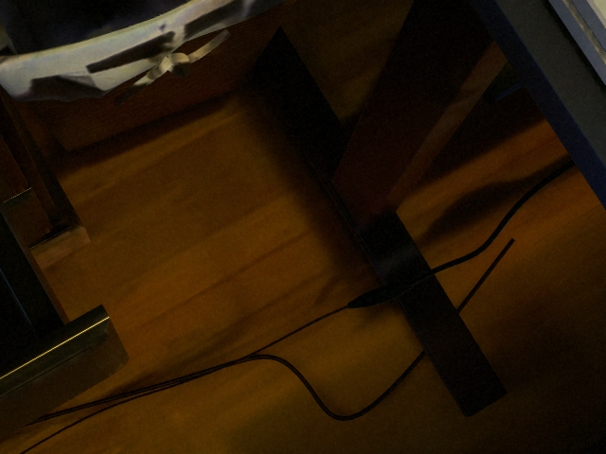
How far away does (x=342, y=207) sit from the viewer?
144.4cm

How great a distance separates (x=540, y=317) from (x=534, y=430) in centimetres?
15.4

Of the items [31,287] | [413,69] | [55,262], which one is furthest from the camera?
[55,262]

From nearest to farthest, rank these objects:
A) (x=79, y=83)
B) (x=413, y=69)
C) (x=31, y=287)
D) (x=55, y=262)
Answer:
(x=31, y=287), (x=413, y=69), (x=79, y=83), (x=55, y=262)

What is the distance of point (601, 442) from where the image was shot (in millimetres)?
1231

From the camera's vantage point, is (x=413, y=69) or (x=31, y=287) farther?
(x=413, y=69)

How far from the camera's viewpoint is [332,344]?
1480mm

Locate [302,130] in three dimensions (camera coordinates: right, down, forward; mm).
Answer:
(-1, -127, 1462)

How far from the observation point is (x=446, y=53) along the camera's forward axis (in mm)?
892

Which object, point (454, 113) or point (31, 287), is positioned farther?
point (454, 113)

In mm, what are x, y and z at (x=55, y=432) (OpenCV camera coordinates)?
(-315, 262, 1411)

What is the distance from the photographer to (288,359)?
4.821 ft

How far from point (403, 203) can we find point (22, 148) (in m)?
0.626

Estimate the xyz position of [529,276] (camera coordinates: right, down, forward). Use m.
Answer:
(0.313, 0.069, 1.529)

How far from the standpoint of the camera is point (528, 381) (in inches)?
58.96

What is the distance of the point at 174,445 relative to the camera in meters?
1.430

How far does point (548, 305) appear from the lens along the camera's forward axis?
152.3 centimetres

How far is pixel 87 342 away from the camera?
1.719 feet

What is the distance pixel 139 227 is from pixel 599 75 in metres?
0.938

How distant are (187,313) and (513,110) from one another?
1.786 ft

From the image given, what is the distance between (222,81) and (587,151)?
0.862m

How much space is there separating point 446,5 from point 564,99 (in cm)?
22.7

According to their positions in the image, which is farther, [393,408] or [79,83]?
[393,408]
